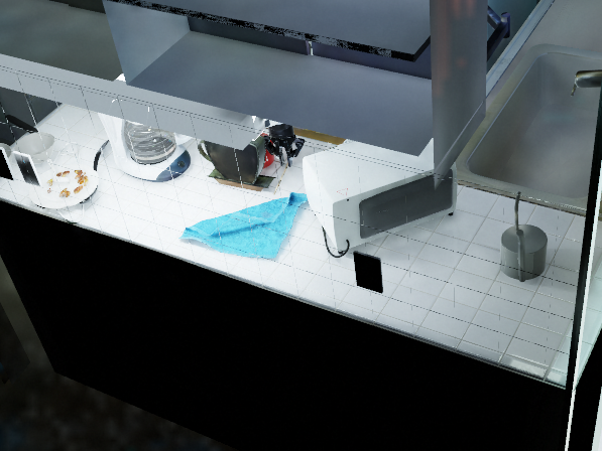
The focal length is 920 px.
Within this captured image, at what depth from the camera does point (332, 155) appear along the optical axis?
99.93 inches

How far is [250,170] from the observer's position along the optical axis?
8.934ft

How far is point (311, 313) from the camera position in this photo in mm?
2456

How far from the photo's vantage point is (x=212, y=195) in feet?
9.140

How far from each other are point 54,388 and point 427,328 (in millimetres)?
1784

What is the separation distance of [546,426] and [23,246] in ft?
5.746

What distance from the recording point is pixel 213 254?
2.591 meters

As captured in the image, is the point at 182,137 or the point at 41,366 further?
the point at 41,366

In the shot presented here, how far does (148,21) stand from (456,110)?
81.8cm

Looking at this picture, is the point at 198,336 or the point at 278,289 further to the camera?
the point at 198,336

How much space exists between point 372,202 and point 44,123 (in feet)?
4.389

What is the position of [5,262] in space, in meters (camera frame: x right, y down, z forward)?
(-1.005, 0.125, 3.184)

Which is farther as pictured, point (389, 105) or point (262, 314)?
point (262, 314)

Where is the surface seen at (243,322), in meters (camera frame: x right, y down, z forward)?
(-0.165, 0.279, 2.657)

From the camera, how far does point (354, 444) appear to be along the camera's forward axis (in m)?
2.781

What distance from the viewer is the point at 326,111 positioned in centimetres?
208.1

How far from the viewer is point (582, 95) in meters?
3.188

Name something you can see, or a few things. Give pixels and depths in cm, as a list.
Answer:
- white plate [47,199]: 283.3 cm
